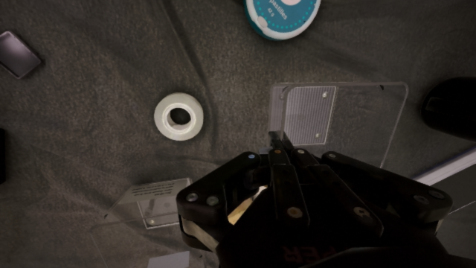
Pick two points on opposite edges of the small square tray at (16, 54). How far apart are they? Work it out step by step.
Actual span ≈ 3.3 cm
Opposite edges: (3, 68), (26, 44)
Apparent span = √((26 - 3)² + (68 - 44)²) = 33 px
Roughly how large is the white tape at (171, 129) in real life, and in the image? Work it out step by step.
Actual span ≈ 5.3 cm
Opposite edges: (154, 116), (203, 116)
Apparent span = 203 - 154 = 49 px
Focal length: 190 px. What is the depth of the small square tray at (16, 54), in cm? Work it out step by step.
Distance = focal length × actual span / apparent span = 190 × 3.3 / 33 = 19.0 cm
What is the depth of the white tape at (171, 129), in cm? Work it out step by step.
Distance = focal length × actual span / apparent span = 190 × 5.3 / 49 = 20.6 cm
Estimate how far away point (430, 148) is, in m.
0.316
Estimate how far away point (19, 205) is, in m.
0.236
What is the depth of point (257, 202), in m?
0.085
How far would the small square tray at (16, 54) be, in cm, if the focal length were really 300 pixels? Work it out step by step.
Distance = focal length × actual span / apparent span = 300 × 3.3 / 33 = 30.0 cm
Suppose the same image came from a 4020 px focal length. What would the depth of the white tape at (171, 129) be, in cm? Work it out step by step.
Distance = focal length × actual span / apparent span = 4020 × 5.3 / 49 = 434.8 cm
